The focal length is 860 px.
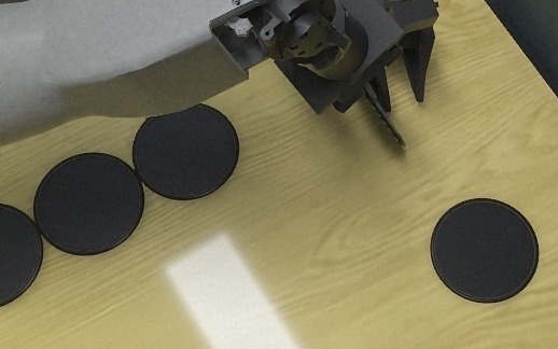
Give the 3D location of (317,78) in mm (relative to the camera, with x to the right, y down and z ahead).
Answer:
(33, -83, 747)

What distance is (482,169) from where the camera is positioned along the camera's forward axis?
3.000 feet

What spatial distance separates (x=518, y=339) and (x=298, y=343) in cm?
22.3

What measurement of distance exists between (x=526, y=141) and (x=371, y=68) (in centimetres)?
26.6

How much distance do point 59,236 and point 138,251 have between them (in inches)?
3.22

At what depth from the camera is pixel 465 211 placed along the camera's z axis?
894 millimetres

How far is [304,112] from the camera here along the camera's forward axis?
0.953 meters

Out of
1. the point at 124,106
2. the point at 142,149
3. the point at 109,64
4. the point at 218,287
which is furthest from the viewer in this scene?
the point at 142,149

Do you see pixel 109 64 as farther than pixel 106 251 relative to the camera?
No

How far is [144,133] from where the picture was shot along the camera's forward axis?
952 mm

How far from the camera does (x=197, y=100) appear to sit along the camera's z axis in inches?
26.44

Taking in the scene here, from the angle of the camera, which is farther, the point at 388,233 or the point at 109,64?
the point at 388,233

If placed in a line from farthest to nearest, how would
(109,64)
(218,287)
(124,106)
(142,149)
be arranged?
(142,149), (218,287), (124,106), (109,64)

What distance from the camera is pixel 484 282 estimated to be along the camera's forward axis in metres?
0.865

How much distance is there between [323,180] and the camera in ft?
3.027

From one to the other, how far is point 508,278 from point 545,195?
10.4 centimetres

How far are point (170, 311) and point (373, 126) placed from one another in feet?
0.959

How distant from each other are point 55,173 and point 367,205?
0.332 metres

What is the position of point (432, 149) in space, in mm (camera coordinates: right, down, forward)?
(167, -28, 927)

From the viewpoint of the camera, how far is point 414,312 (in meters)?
0.864

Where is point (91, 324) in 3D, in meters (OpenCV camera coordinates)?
(-0.187, 0.151, 0.884)

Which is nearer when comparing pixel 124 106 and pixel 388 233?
pixel 124 106

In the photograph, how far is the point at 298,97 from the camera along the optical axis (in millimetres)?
960
